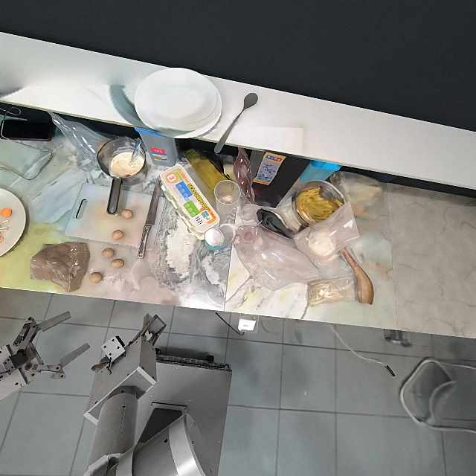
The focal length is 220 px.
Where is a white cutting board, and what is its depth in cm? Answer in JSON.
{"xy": [96, 198], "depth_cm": 76.7}
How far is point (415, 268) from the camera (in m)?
0.867
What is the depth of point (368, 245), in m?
0.866
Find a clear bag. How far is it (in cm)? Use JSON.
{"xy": [87, 137], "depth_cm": 74.4}
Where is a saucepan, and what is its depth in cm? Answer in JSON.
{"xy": [120, 158], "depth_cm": 78.9}
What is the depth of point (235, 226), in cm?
81.5
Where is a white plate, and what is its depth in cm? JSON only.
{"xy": [187, 103], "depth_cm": 53.5}
